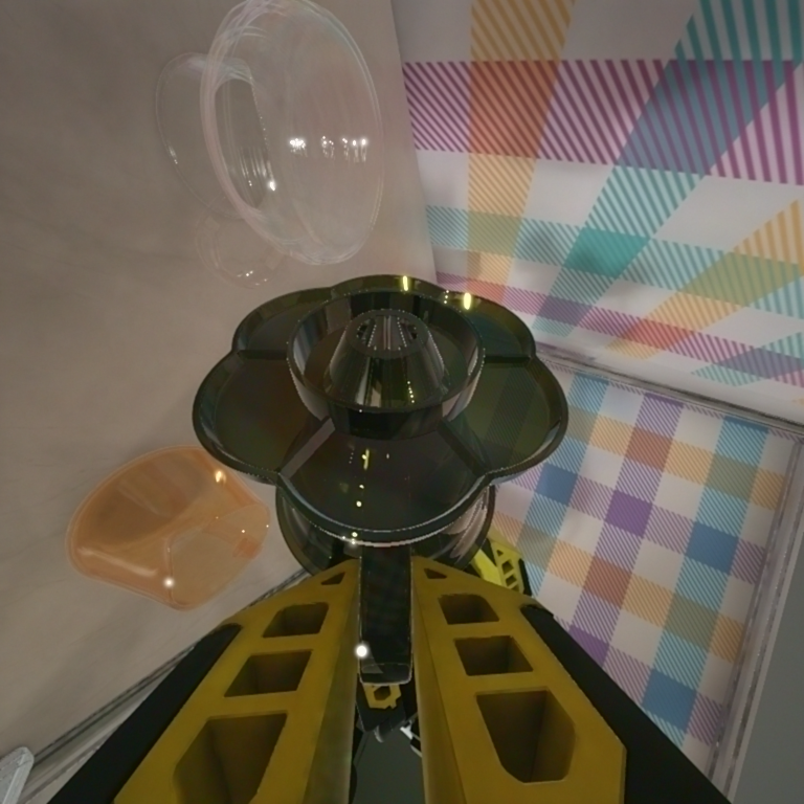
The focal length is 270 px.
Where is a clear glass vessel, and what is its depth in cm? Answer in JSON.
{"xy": [266, 93], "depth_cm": 10.8}
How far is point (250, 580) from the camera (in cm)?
39.2
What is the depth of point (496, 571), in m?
0.201
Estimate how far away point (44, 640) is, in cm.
18.6
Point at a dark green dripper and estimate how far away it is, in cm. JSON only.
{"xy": [397, 418], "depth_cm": 5.8}
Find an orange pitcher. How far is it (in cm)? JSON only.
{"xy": [180, 519], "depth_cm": 16.5}
